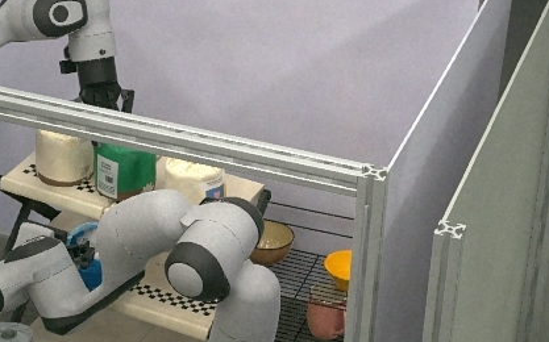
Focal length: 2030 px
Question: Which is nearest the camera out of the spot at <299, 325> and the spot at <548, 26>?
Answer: the spot at <548, 26>

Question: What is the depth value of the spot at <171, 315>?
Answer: 4.01 m

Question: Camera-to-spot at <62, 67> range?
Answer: 3.95 m

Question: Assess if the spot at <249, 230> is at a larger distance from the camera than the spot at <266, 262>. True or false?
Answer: false

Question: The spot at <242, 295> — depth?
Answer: 3.41 m

